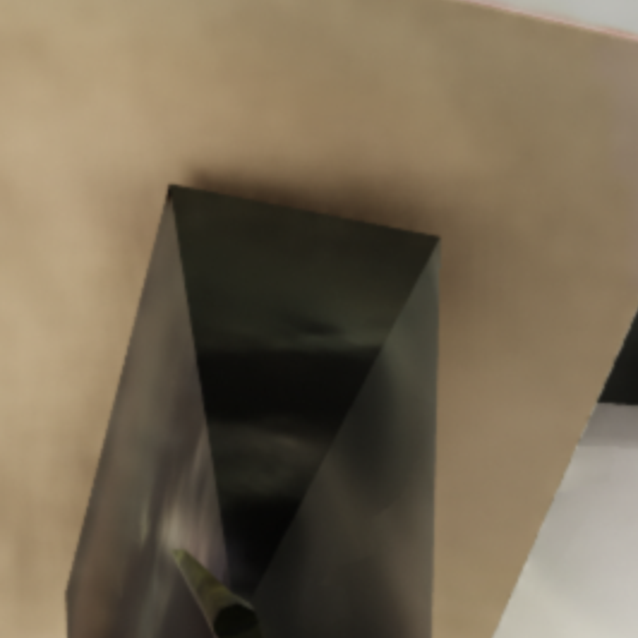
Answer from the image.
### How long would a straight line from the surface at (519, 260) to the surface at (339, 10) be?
About 0.046 m.

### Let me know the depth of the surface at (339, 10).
About 0.228 m.

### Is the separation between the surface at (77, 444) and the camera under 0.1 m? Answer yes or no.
No.

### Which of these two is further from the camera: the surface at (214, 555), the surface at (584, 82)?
The surface at (584, 82).

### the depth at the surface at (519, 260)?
About 0.250 m.

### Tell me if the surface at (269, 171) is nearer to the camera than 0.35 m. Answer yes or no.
Yes.

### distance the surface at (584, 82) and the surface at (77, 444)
About 0.089 m.

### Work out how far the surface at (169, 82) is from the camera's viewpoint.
About 0.231 m.

